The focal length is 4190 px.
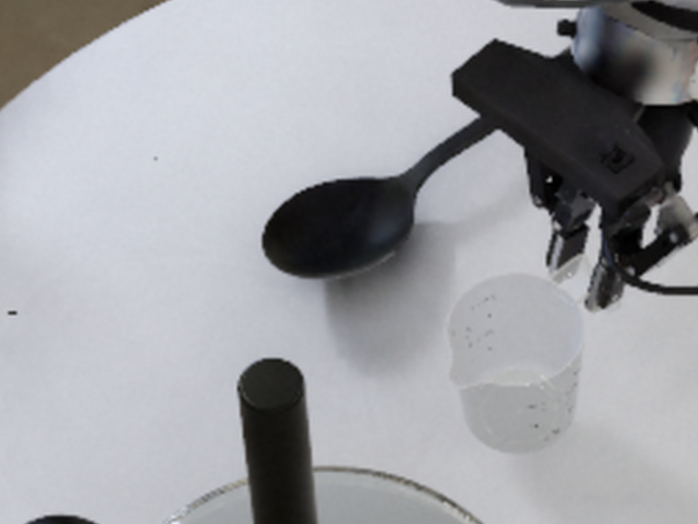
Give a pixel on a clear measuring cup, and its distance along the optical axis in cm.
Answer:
(525,384), 242.1 cm

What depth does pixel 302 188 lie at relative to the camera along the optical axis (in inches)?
104.00

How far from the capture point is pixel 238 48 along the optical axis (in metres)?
2.711

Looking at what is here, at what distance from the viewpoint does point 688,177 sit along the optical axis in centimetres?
263.4

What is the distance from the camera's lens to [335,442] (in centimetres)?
252.8

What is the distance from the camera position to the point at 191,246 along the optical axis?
261.9 centimetres

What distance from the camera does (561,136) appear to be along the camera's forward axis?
90.68 inches

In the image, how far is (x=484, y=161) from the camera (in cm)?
264.8

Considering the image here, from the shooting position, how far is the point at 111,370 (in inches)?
101.01

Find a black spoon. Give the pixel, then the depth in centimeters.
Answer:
(362, 224), 261.8 centimeters
